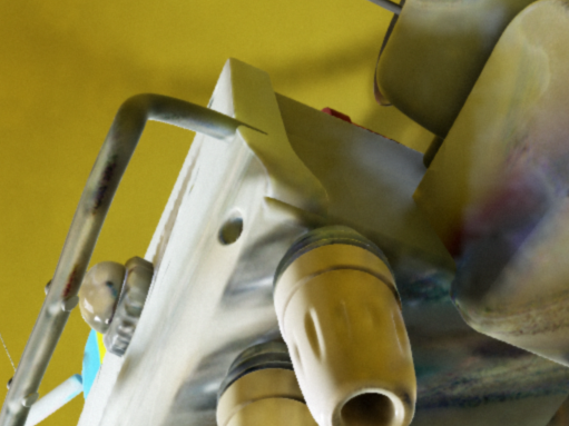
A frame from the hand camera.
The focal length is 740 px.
### Distance of the sewing machine tension knob at x=373, y=408 from the lens (centimeters)? No need to be exact. Don't use digits.
Eleven centimetres

### From where this photo was taken, how far away is the spot at pixel x=483, y=148 (centimeters)? No need to be exact. Don't use digits.
Sixteen centimetres

### Between the spot at pixel x=503, y=362 and the spot at pixel x=11, y=65, what's closest to the camera?
The spot at pixel x=503, y=362

### I want to know how far the spot at pixel x=229, y=409 is from the camera. I need it in centimeters. No need to be exact. Don't use digits.
Fourteen centimetres

